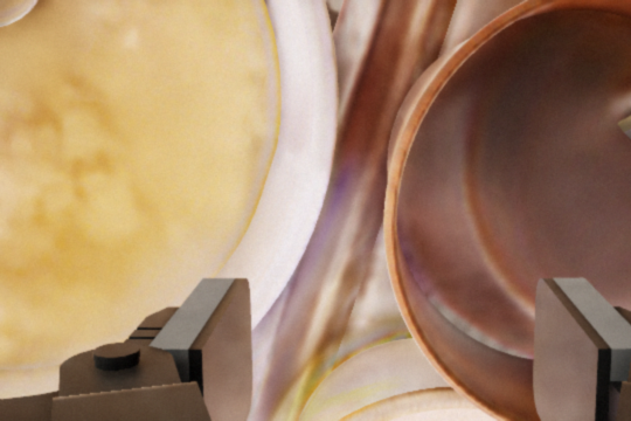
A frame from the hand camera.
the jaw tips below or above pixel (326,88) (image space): below
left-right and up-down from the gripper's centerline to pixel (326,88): 0.7 in to the left and 1.3 in up
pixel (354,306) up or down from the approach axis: down
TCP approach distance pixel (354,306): 8.6 in
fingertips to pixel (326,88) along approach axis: 5.7 in
